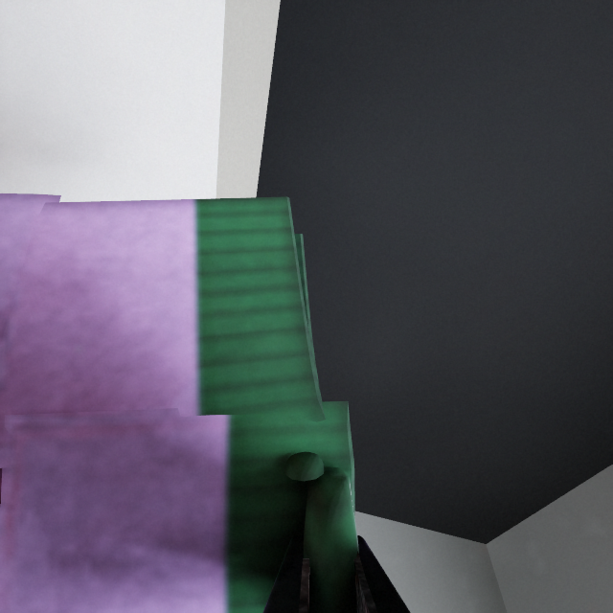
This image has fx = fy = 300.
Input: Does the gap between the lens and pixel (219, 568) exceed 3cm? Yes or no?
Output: yes
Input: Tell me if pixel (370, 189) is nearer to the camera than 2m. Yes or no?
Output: yes
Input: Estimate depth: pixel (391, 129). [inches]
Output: Roughly 34.3in from the viewpoint.
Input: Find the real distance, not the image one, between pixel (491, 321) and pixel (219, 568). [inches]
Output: It comes to 52.6in.
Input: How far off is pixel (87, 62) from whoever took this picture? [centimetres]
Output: I'd estimate 31.3cm.
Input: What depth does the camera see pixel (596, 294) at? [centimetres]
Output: Estimated at 106.1cm.
